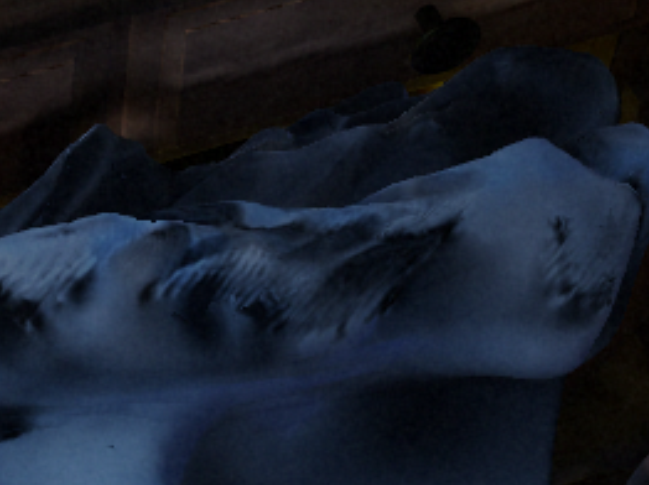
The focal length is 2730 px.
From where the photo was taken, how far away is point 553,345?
0.890 metres

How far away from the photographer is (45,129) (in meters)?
1.050

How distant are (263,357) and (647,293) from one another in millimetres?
232

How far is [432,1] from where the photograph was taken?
3.592 feet

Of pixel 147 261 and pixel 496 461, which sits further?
pixel 496 461

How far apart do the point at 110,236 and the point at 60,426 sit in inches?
3.65

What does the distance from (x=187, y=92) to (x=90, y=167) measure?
6.10 inches

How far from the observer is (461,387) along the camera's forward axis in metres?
0.947

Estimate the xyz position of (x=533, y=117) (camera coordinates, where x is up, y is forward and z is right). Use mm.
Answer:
(43, 948, 72)

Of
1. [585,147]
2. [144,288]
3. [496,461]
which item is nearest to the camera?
[144,288]

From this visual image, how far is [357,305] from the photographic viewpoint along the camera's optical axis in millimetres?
840

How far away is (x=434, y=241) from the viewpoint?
2.791ft

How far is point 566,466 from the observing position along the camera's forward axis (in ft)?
4.048

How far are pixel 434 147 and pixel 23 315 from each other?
18.7cm

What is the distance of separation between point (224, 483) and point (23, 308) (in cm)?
15.0

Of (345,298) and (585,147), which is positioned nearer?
(345,298)

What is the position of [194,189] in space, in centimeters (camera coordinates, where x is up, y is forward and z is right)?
(1.8, 93.5, -4.5)

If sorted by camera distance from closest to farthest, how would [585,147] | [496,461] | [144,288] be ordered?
[144,288] < [585,147] < [496,461]

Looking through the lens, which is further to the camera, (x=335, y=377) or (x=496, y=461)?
(x=496, y=461)

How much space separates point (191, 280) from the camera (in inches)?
32.21

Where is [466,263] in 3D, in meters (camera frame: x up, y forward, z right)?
(-0.007, 0.864, 0.045)

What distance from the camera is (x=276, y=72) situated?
108.7 centimetres

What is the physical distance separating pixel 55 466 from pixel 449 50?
28.1 cm
